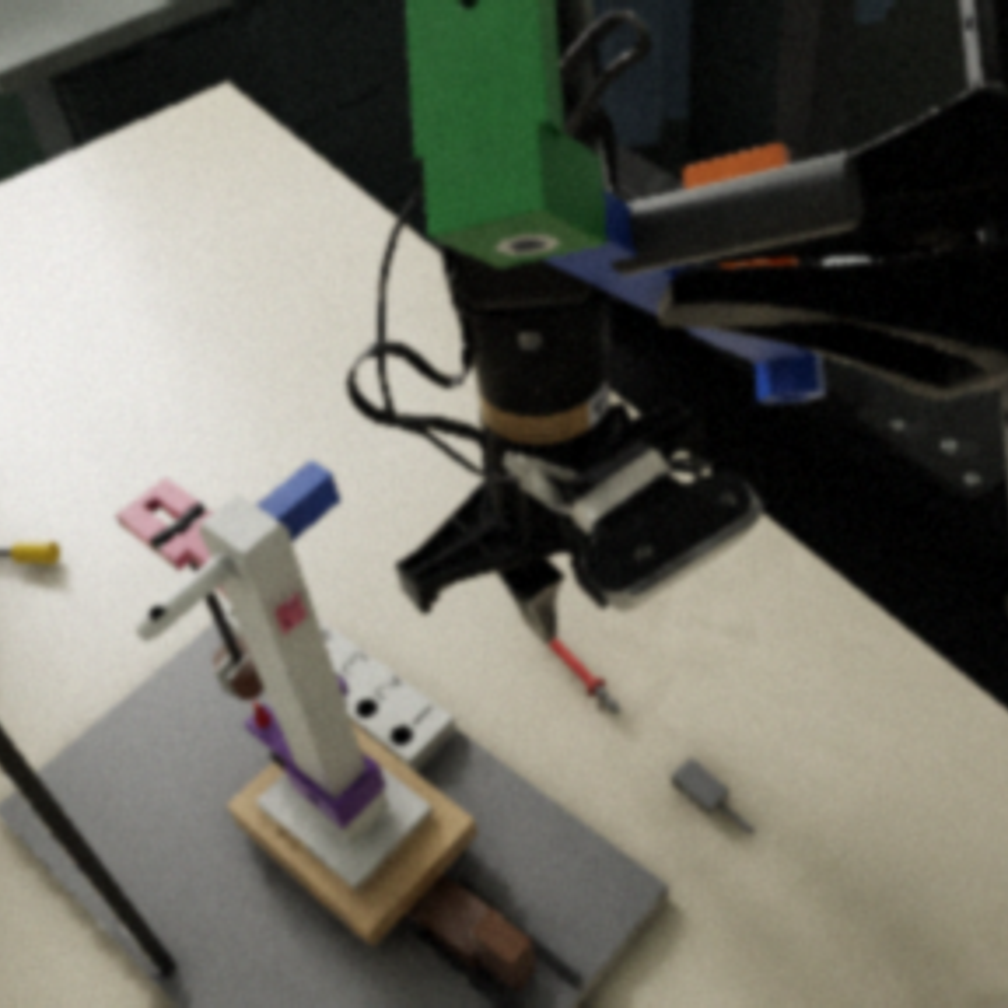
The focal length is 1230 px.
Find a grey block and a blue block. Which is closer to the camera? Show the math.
Grey block: pixel (687, 778), depth: about 61.8 cm
Blue block: pixel (288, 498), depth: about 44.3 cm
Comparison: 44.3 < 61.8
Closer to the camera: blue block
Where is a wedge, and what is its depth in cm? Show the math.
Position in the image: (495, 950)
Edges: (425, 892), (527, 976)
Size in pixels = sqrt((527 - 425)^2 + (976 - 892)^2) = 132 px
Actual size: about 6.2 cm
Distance = focal length * actual size / size in pixels = 1230 * 6.2 / 132 = 57.8 cm
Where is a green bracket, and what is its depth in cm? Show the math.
Position in the image: (498, 64)
Edges: (413, 138), (563, 124)
Size in pixels = sqrt((563 - 413)^2 + (138 - 124)^2) = 151 px
Actual size: about 2.7 cm
Distance = focal length * actual size / size in pixels = 1230 * 2.7 / 151 = 22.0 cm
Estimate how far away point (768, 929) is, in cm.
57.3
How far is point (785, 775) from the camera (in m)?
0.623
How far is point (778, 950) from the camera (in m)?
0.566
